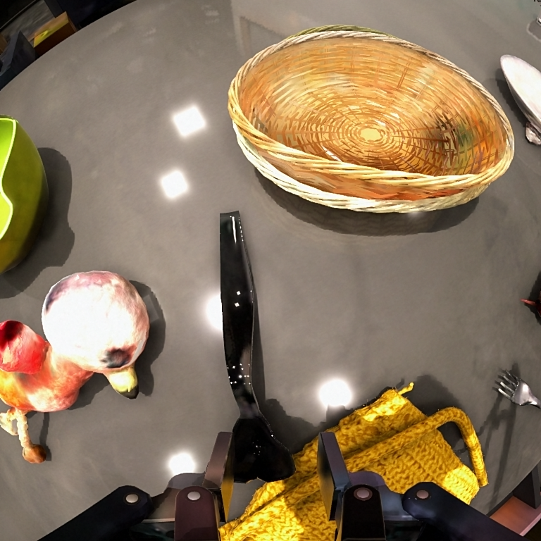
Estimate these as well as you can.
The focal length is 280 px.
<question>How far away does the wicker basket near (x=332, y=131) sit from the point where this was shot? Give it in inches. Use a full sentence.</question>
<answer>The range from the camera to the wicker basket near (x=332, y=131) is 8.7 in.</answer>
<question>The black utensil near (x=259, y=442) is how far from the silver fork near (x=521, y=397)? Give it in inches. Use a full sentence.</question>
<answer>The distance of the silver fork near (x=521, y=397) from the black utensil near (x=259, y=442) is about 10.2 in.</answer>
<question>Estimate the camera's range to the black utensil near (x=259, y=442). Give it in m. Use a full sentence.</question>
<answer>The black utensil near (x=259, y=442) lies at roughly 0.185 m from the camera.</answer>
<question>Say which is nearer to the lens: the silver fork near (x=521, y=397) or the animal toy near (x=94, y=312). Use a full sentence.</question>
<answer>Comparing the silver fork near (x=521, y=397) with the animal toy near (x=94, y=312), the nearer to the camera is the animal toy.</answer>
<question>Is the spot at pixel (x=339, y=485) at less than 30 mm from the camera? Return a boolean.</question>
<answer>false</answer>
